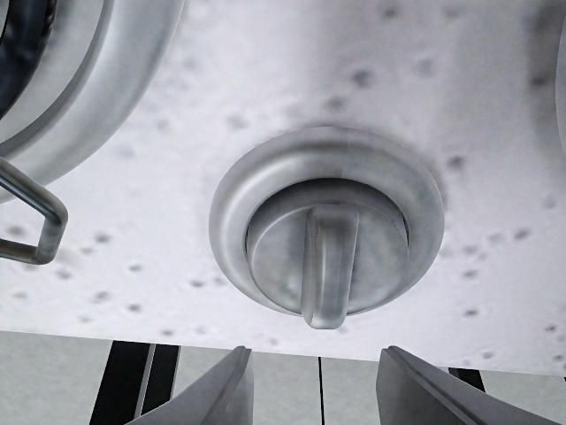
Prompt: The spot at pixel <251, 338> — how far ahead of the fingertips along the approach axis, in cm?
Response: 4.2 centimeters

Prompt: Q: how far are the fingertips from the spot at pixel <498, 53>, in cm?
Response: 6.8 centimeters

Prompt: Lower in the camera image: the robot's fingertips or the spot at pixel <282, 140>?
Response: the robot's fingertips

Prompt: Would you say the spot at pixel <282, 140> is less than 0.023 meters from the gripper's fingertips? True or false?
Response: false

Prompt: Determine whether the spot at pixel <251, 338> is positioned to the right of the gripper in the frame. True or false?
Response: false

